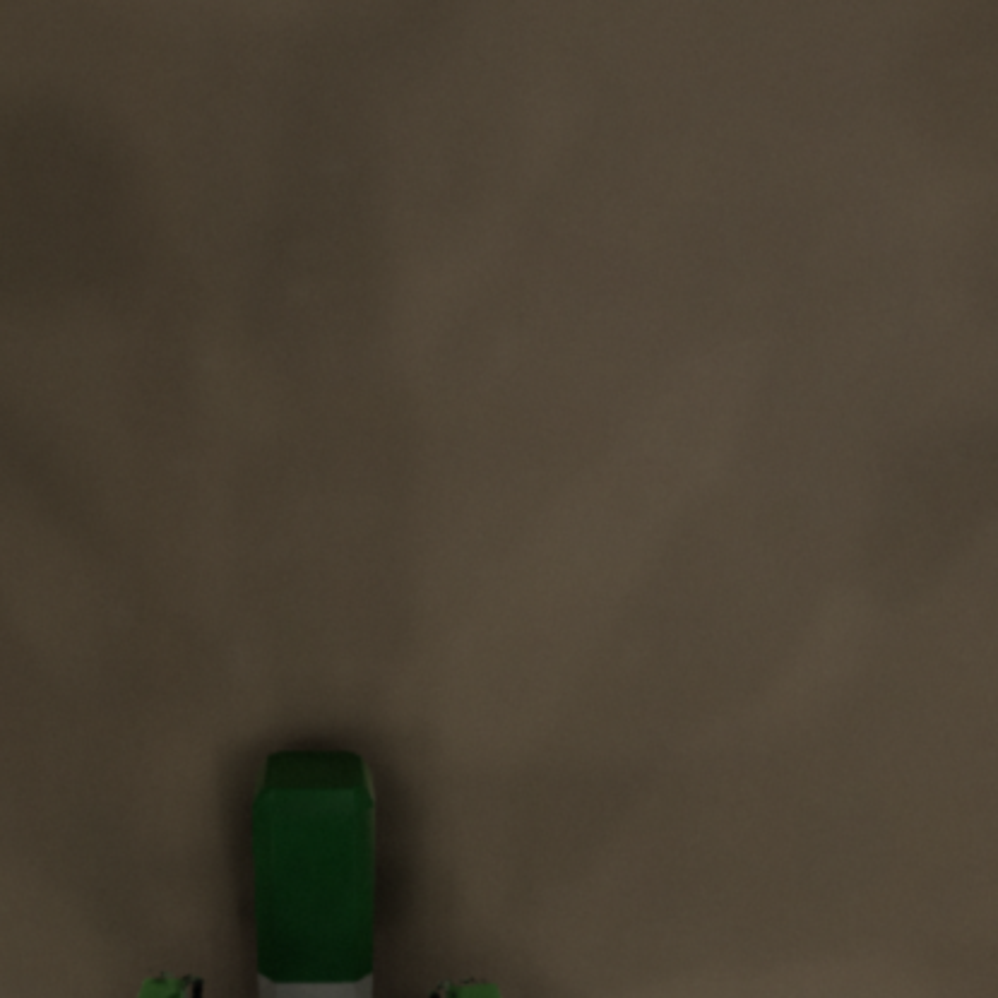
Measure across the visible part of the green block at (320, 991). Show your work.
Physical size ≈ 1.6 cm
Edge pixels: (259, 991), (372, 991)
Size in the image = 372 - 259 = 113 px
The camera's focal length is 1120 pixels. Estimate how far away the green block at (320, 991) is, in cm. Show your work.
Depth = focal length × physical size / size in the image = 1120 × 1.6 / 113 = 15.9 cm
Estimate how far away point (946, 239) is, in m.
0.138
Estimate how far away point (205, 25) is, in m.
0.128
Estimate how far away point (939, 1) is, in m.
0.128
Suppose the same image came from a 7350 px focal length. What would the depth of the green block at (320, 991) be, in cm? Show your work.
Depth = focal length × physical size / size in the image = 7350 × 1.6 / 113 = 104.1 cm
